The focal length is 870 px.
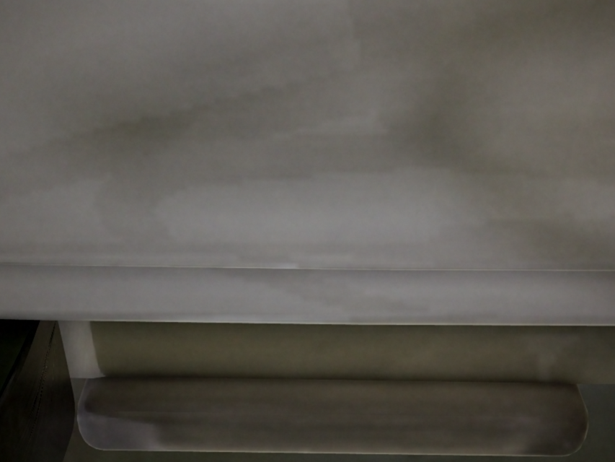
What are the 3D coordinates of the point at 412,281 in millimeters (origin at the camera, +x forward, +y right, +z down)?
(103, 12, 6)

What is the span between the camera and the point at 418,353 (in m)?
0.13

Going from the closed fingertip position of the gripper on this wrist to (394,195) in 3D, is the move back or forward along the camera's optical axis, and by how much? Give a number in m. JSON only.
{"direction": "back", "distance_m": 0.038}

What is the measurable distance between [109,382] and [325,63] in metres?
0.07

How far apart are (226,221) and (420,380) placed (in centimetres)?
5.2

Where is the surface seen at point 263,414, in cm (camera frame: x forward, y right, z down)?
(13.1, -0.7, 2.8)

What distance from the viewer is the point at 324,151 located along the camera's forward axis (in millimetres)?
93

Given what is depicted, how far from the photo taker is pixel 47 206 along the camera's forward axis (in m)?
0.10

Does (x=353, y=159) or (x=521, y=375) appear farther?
(x=521, y=375)

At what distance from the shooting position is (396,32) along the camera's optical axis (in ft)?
0.28

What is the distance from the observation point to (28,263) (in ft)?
0.33

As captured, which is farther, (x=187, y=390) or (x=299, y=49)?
(x=187, y=390)

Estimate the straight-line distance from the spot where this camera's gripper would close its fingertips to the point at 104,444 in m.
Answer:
0.05

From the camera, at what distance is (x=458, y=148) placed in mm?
92

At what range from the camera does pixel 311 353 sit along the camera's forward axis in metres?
0.13

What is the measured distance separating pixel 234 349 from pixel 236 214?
0.135 feet

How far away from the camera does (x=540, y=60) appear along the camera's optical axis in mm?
87

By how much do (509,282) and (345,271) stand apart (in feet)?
0.06

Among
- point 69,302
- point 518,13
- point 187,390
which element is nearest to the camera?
point 518,13

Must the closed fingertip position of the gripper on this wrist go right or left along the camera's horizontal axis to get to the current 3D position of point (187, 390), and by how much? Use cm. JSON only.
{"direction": "left", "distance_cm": 2.8}

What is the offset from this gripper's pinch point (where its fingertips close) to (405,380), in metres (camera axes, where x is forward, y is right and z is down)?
(0.002, 0.006, 0.013)

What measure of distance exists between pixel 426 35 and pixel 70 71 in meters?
0.04

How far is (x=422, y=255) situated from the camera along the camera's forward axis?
0.10 m

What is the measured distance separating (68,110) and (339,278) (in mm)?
36

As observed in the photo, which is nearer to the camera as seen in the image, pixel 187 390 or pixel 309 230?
pixel 309 230

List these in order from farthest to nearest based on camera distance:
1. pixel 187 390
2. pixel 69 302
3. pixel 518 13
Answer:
pixel 187 390
pixel 69 302
pixel 518 13

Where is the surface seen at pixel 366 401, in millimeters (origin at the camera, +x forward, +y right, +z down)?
(132, 9, 26)
